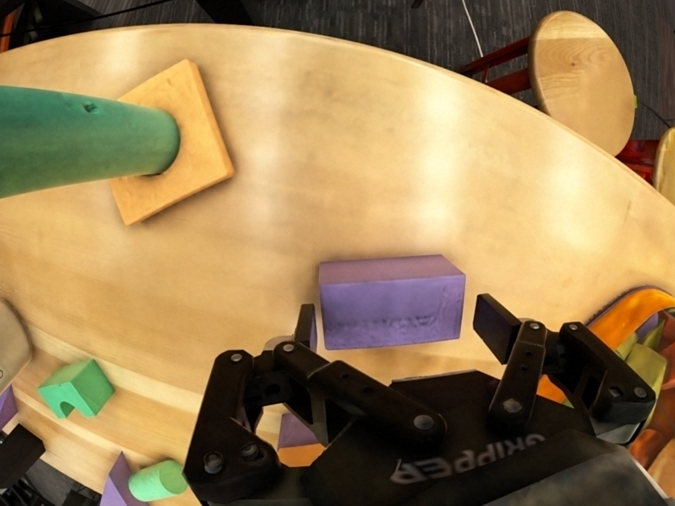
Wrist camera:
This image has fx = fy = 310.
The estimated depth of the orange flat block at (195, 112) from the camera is 14.4cm.
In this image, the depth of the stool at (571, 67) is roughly 41.0cm.
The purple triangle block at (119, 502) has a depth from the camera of 22.5cm.
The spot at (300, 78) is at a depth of 15.5cm.
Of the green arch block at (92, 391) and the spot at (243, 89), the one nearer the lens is the spot at (243, 89).
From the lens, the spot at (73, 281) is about 18.5cm away.
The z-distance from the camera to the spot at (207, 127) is 14.6cm.
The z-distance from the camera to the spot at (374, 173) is 17.2cm.
